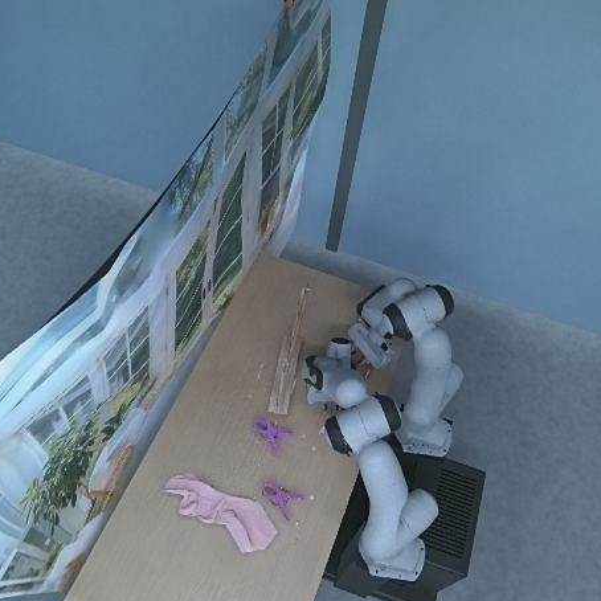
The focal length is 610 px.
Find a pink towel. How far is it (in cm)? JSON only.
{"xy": [196, 502], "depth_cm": 204.9}
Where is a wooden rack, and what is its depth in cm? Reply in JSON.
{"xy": [277, 405], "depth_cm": 225.8}
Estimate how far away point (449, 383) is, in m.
1.95
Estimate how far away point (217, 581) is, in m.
1.94
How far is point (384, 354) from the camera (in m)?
2.27
